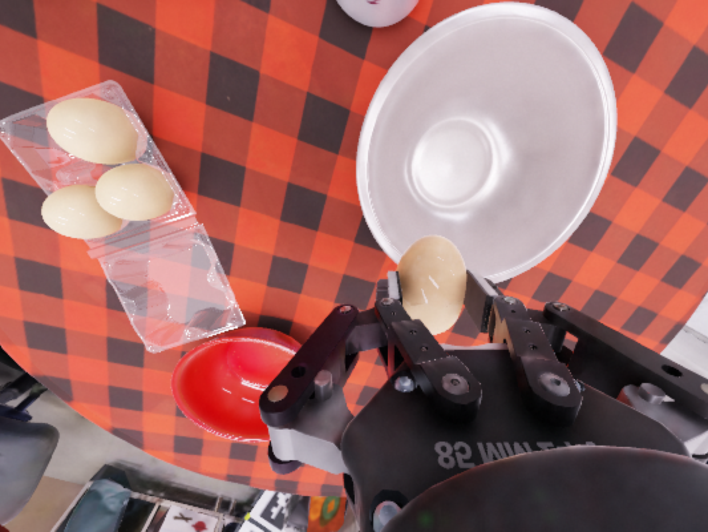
Operator: From the camera, how far is the bowl at (518, 115)?
Robot: About 23.2cm
Operator: Compute the depth difference, the egg at (425, 264) minus the spot at (404, 476).
Robot: About 8.7cm
Operator: Could you check if the spot at (20, 180) is closer to the camera than 20cm?
Robot: No
Operator: What's the range from the camera to the spot at (589, 92)?
Robot: About 18.1cm
Operator: Can you tell how far the spot at (619, 186) is from the camera?
Robot: About 27.6cm
